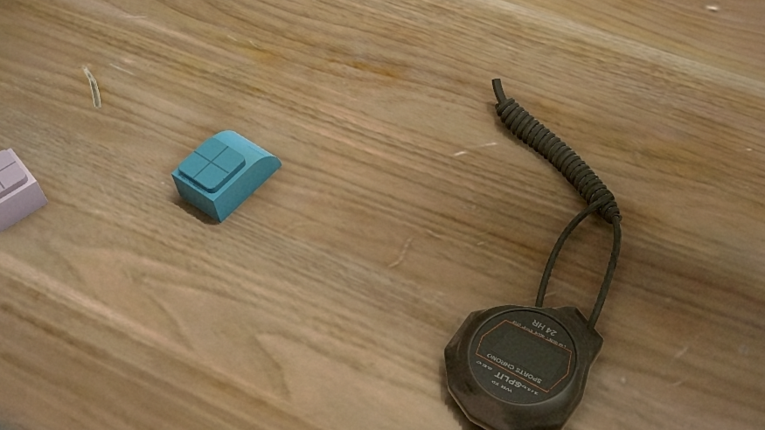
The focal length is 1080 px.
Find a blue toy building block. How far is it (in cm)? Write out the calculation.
Position in the image: (208, 188)
Edges: (190, 202), (253, 143)
Apparent span = √((253 − 190)² + (202 − 143)²) = 86 px
Physical span ≈ 4.6 cm
Depth = focal length × physical span / apparent span = 1080 × 4.6 / 86 = 57.8 cm
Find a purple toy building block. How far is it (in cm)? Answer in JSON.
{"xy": [7, 187], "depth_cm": 56.2}
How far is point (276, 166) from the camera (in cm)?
57.8
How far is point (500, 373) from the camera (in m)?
0.47
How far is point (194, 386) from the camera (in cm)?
50.3
